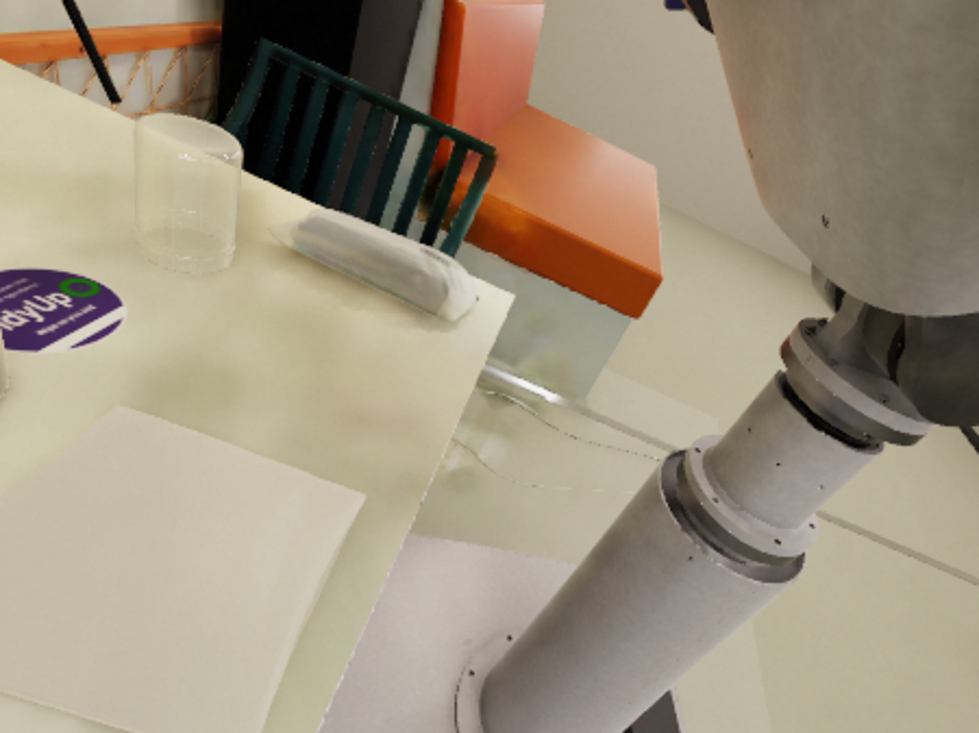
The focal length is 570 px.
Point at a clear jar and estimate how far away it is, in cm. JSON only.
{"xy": [207, 159], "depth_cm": 55.0}
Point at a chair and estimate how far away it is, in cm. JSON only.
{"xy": [429, 235], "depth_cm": 123.9}
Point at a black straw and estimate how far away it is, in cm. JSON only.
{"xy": [94, 57], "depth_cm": 61.4}
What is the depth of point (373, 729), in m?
0.740
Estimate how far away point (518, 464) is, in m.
1.696
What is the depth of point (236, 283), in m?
0.634
